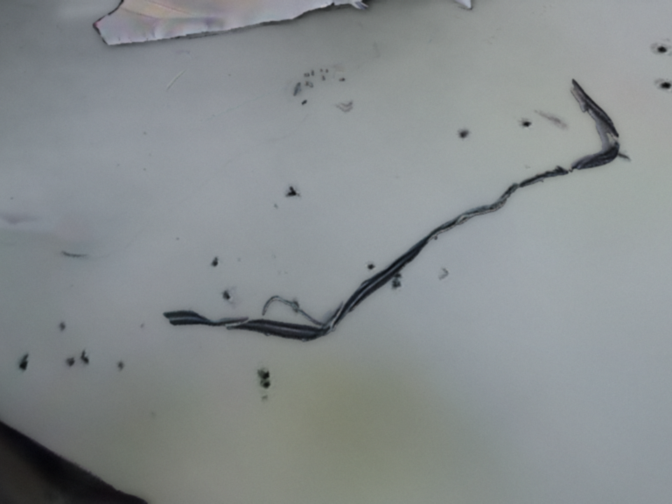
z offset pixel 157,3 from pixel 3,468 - 0.25 m
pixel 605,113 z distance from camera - 1.84 m
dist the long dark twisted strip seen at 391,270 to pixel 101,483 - 0.40 m
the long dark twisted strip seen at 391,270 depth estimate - 1.78 m
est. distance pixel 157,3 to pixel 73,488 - 0.61 m
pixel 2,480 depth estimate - 1.68 m
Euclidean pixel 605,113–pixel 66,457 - 0.72 m
